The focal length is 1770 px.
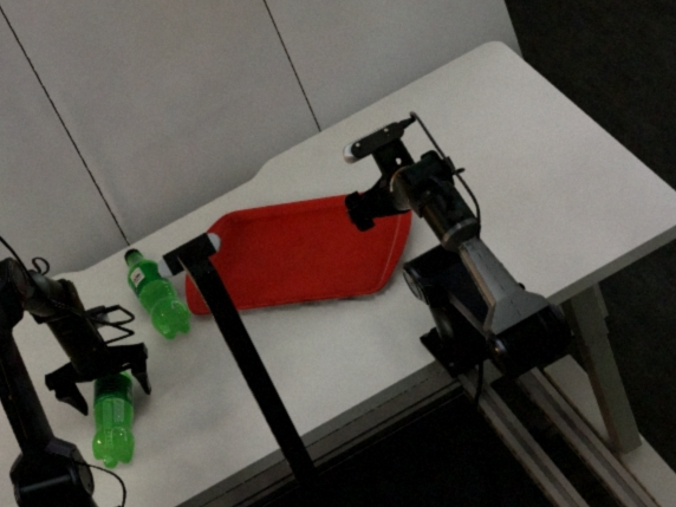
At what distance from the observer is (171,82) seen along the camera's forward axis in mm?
3057

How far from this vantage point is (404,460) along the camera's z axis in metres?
2.46

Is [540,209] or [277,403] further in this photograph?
[540,209]

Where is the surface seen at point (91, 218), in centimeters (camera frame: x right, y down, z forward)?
(-43.6, -6.3, 312.6)

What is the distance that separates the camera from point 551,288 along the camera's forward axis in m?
2.69

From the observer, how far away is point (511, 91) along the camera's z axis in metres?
3.11

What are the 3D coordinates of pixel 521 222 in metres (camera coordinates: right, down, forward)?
(0.294, -0.049, 2.829)

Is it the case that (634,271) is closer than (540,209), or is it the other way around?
(540,209)

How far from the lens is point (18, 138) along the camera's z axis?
299.7 centimetres

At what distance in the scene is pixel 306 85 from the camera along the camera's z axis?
10.371ft

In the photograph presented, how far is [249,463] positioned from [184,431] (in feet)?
0.50

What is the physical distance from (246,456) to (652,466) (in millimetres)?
1008

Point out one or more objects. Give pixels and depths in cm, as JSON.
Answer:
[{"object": "green bottle", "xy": [117, 435], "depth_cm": 267.8}]

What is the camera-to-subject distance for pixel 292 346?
2.79 meters

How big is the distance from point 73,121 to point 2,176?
154 mm

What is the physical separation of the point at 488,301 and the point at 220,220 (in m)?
0.93

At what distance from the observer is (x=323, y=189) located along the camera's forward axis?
10.102 feet

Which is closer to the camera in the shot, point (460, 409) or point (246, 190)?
point (460, 409)
